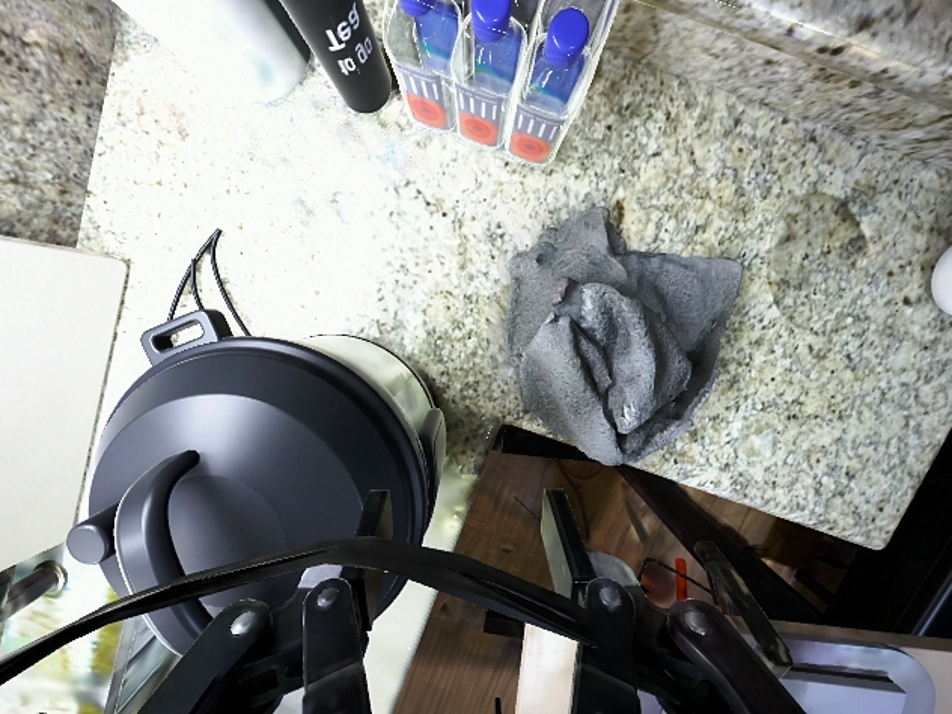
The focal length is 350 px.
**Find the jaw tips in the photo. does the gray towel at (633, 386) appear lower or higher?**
Higher.

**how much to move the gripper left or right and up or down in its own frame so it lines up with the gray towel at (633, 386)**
Right by 177 mm and down by 53 mm.

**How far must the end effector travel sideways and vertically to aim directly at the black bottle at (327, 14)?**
Left by 114 mm and up by 272 mm.

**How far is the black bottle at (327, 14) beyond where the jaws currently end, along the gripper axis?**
Around 257 mm.

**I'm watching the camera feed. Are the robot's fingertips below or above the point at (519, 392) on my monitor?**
Below.

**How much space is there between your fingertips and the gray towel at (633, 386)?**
Around 291 mm.

